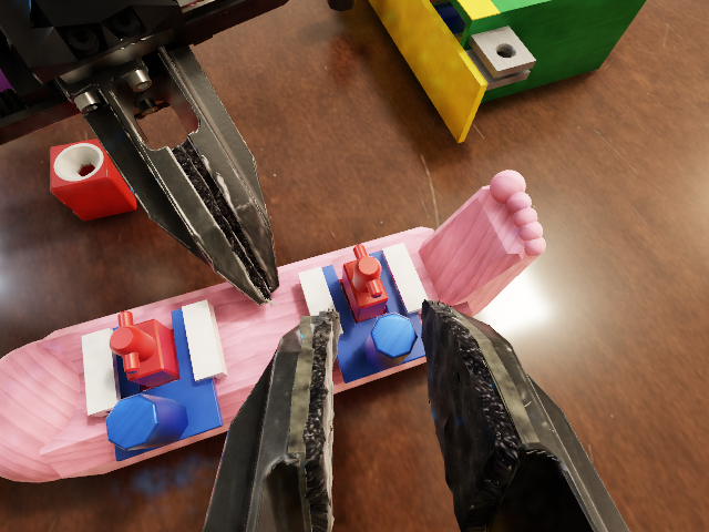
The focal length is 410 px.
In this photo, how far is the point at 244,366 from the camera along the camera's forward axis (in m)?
0.130

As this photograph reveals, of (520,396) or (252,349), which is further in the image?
(252,349)

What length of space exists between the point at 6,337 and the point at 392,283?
163 mm

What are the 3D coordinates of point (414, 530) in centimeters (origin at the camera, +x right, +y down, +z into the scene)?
(2.2, 9.6, 14.8)

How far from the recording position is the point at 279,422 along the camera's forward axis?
0.072m

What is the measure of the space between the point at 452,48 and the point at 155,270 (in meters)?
0.172

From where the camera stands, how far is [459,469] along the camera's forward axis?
0.083 metres

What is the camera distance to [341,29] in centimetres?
25.5

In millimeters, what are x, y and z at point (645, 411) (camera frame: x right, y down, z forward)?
(120, 60, 169)

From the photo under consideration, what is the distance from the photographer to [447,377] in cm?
9.0

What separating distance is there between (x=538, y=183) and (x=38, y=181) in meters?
0.252

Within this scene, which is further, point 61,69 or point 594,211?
point 594,211

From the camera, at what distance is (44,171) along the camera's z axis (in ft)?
0.668

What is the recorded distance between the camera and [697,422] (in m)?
0.168

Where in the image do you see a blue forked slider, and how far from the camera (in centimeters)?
(146, 427), 9.8 centimeters

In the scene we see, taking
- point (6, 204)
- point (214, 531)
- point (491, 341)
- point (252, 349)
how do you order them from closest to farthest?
point (214, 531) < point (491, 341) < point (252, 349) < point (6, 204)

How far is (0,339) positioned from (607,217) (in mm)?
283

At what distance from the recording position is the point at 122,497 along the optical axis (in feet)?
0.487

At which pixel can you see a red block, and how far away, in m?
[155,366], 0.115 m
